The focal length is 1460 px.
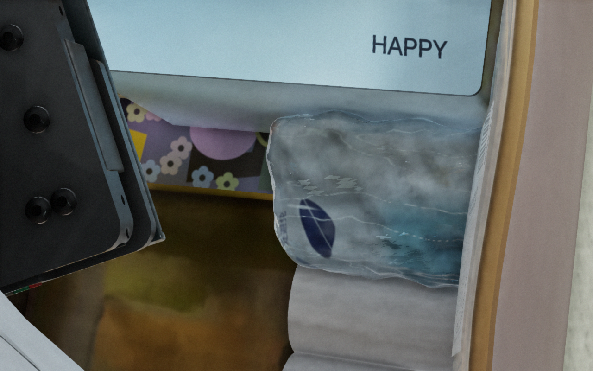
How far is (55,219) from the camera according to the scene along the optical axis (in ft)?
1.054

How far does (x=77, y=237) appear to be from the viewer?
12.63 inches

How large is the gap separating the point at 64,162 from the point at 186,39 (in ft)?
0.634

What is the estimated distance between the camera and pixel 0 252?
32.3 cm

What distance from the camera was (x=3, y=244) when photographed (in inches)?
12.71

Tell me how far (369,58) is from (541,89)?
6.7 centimetres

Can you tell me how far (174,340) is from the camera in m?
0.628

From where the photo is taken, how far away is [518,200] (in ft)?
1.379

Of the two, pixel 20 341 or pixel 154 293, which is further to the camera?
pixel 154 293

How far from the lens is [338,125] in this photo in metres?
0.534

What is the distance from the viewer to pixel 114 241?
32.0 centimetres

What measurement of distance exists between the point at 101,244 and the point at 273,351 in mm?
302

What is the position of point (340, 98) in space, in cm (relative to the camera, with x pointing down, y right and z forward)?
(-3.1, 1.5, 51.7)

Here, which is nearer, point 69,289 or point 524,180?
point 524,180

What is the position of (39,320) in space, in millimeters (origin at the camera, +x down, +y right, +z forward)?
(60, -114, 647)

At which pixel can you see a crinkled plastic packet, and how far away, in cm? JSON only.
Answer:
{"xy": [325, 177], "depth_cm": 54.3}

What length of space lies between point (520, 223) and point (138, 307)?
245 millimetres

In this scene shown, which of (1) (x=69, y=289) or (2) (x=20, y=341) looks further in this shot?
(1) (x=69, y=289)
